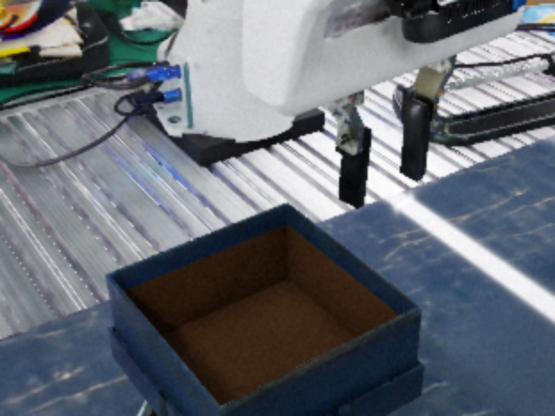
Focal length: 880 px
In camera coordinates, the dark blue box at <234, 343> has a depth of 60.9 cm.
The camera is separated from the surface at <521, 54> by 126.3 cm.
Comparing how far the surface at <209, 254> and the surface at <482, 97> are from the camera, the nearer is the surface at <209, 254>.
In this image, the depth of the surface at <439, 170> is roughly 98.9 cm.
